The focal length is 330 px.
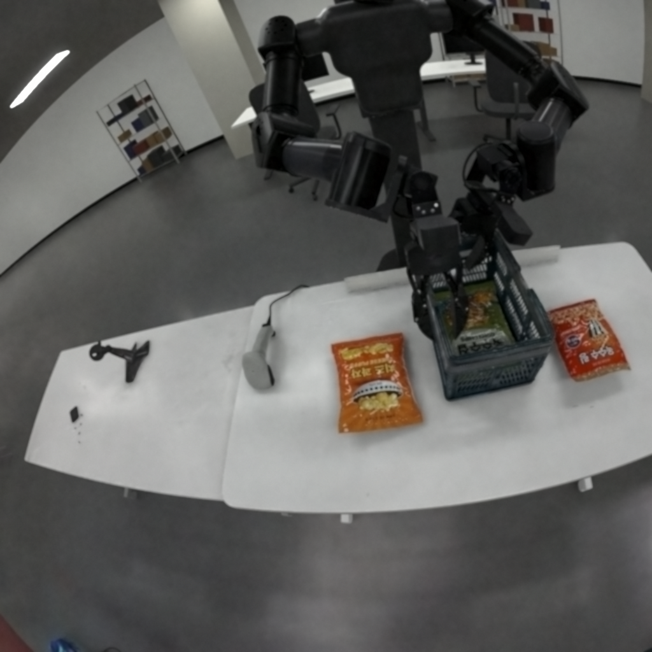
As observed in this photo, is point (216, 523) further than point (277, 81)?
Yes

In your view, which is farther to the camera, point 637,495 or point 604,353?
point 637,495

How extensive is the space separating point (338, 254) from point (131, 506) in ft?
6.766

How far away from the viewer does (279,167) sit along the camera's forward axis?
580 millimetres

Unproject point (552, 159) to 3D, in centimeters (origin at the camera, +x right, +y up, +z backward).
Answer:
(39.5, 29.0, -42.5)

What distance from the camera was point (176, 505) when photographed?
4.611ft

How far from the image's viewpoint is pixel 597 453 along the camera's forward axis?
449 millimetres

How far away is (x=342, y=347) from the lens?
2.417ft

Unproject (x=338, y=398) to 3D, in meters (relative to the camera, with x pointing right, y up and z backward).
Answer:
(0.027, -0.159, -0.703)

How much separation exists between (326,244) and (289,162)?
68.77 inches

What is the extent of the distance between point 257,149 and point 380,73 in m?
0.397

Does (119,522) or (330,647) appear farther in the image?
(119,522)

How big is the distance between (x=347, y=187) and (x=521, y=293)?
1.311ft

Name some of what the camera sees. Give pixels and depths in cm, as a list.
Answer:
- dark blue crate (537, 313): 50.6 cm
- grey scanner (254, 360): 73.0 cm
- black scanner stand (139, 354): 103.3 cm
- orange red snack bag (582, 337): 54.0 cm

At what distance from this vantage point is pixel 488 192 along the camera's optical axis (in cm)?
49.7

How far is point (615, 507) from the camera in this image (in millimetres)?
813

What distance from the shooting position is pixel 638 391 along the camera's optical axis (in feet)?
1.549

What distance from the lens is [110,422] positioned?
0.914m
